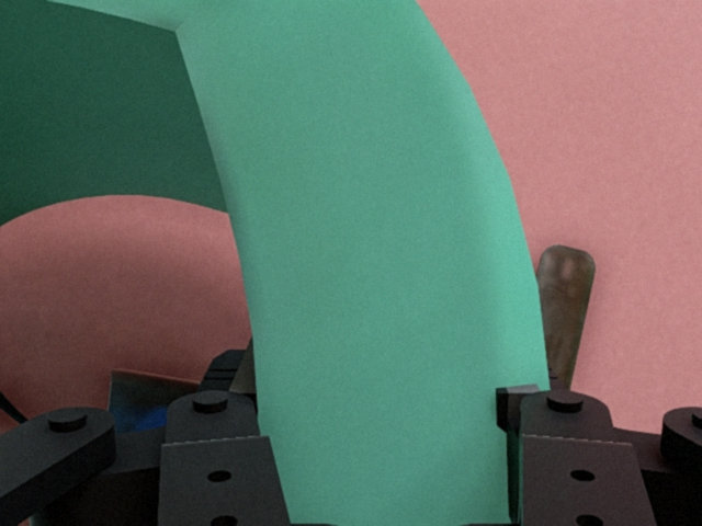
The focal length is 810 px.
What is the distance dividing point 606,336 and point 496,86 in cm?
10.9

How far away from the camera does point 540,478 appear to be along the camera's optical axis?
83 mm

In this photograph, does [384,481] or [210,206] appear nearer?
[384,481]

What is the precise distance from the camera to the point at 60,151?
0.755 feet

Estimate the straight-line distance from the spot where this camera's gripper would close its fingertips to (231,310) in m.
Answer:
0.172

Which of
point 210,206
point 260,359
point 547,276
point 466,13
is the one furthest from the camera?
point 466,13

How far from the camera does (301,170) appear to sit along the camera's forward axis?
0.121m

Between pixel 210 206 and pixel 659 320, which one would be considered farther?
pixel 659 320

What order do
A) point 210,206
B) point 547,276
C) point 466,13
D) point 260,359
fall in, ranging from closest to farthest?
point 260,359, point 210,206, point 547,276, point 466,13

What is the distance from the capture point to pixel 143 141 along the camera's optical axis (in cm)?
20.9

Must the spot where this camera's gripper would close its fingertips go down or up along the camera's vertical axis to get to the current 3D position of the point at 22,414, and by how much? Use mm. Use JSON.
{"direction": "down", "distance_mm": 34}

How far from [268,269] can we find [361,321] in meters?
0.016

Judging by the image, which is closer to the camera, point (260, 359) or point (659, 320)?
point (260, 359)

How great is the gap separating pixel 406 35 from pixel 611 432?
67 mm

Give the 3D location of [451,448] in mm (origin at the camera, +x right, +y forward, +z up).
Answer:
(15, 119, -27)

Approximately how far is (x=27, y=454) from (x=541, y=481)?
6.1 cm

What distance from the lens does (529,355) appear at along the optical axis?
12.4 centimetres

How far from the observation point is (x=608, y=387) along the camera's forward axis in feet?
1.012

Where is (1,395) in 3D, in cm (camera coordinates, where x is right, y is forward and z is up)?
(-13.3, 30.6, -5.0)

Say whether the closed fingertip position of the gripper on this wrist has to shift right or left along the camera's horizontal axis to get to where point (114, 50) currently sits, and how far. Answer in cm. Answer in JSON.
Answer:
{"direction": "left", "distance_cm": 4.7}

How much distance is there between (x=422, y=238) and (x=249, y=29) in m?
0.042

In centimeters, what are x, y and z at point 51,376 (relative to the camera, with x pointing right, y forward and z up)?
(-11.7, 31.4, -4.4)

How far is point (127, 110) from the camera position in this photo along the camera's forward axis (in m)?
0.180

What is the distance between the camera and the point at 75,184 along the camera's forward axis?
0.897 feet

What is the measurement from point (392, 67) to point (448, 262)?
0.105ft

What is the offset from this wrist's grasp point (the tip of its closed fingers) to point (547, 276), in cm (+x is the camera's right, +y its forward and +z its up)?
(7.1, 15.7, 1.8)

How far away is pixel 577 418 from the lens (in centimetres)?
10.9
